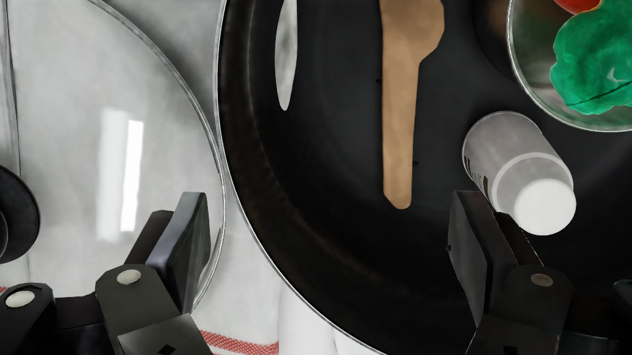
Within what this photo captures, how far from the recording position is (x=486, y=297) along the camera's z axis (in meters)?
0.125

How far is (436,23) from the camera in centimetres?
28.5

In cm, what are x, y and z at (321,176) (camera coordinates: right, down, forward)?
(0.3, -0.1, 31.1)

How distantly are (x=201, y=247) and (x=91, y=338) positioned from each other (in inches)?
1.76

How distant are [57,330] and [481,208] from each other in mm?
98

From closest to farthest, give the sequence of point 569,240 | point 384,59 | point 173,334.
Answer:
point 173,334, point 384,59, point 569,240

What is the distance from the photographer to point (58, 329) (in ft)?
0.352

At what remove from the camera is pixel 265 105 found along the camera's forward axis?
0.283 meters

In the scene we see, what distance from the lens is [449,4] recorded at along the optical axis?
0.285 meters

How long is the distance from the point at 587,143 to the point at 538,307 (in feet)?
0.763

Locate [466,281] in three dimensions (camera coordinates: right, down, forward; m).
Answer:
(0.037, 0.026, 0.143)

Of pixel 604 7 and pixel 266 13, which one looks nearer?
pixel 604 7

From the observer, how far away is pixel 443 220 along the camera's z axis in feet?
1.070

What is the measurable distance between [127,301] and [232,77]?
0.425ft

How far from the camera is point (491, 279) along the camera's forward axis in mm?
123

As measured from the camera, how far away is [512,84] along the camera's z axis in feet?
0.983
